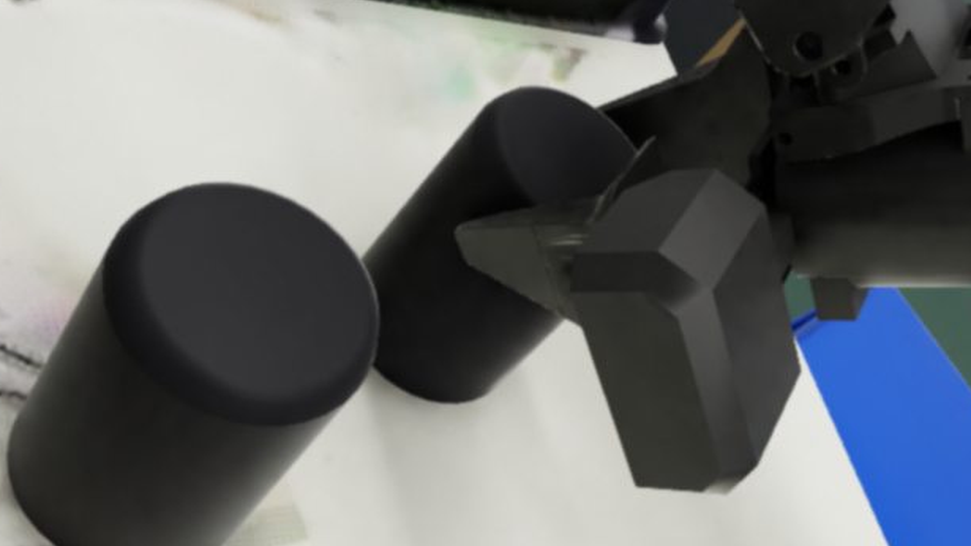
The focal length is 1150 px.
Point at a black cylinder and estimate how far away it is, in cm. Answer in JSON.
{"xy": [198, 300], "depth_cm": 23.1}
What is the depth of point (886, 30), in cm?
23.4
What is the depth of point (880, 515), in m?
0.964
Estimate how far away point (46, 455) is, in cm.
26.3
